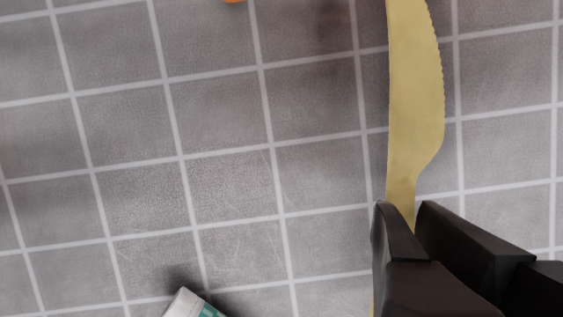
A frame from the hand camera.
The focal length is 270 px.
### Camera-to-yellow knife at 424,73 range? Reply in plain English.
4 inches from the camera.

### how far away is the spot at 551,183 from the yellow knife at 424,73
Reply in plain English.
Estimated: 4 inches.

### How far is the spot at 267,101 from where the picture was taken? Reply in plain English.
It's 5 inches away.

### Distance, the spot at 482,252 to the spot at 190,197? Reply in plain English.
Around 5 inches, point to point.

